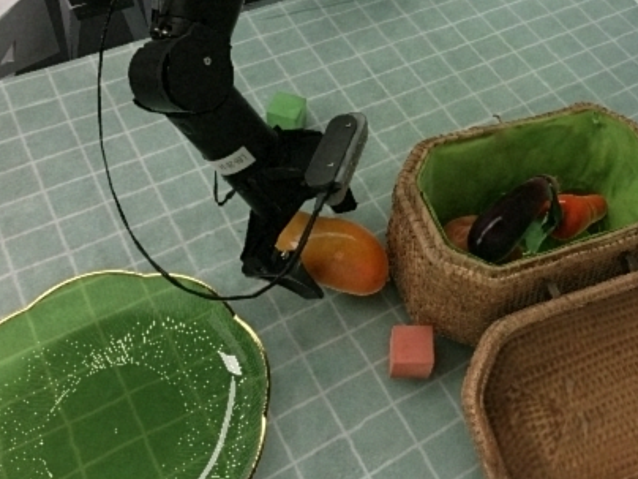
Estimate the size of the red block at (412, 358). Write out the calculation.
Actual span ≈ 4.6 cm
Endpoints: (412, 325), (412, 377)
Apparent span = 377 - 325 = 52 px
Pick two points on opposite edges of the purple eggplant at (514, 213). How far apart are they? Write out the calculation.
Actual span ≈ 3.8 cm
Endpoints: (496, 199), (529, 225)
Apparent span = √((529 - 496)² + (225 - 199)²) = 42 px
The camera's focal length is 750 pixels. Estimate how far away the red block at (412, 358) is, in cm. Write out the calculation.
Distance from the camera = focal length × actual span / apparent span = 750 × 4.6 / 52 = 66.3 cm
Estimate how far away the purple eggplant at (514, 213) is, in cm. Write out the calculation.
Distance from the camera = focal length × actual span / apparent span = 750 × 3.8 / 42 = 67.9 cm
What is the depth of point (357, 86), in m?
0.895
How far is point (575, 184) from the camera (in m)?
0.799
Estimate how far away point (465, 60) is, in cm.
95.2
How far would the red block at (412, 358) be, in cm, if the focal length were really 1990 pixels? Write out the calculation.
Distance from the camera = focal length × actual span / apparent span = 1990 × 4.6 / 52 = 176.0 cm
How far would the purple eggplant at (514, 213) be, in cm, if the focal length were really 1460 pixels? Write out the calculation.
Distance from the camera = focal length × actual span / apparent span = 1460 × 3.8 / 42 = 132.1 cm
